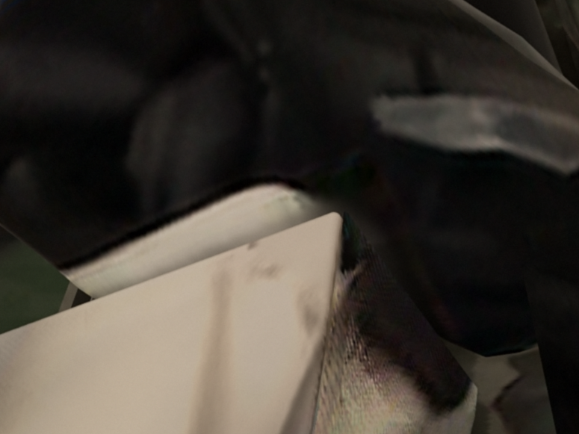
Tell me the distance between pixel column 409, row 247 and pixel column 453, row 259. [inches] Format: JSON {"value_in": 1.2}
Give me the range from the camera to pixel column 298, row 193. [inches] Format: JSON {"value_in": 21.9}
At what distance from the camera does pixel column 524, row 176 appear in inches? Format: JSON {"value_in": 19.4}
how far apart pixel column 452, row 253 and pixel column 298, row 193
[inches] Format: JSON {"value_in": 4.9}
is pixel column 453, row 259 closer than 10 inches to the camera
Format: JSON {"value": false}
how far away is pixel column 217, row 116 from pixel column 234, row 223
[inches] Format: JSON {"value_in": 3.3}
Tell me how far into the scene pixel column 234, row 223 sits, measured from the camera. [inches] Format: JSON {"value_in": 22.4}
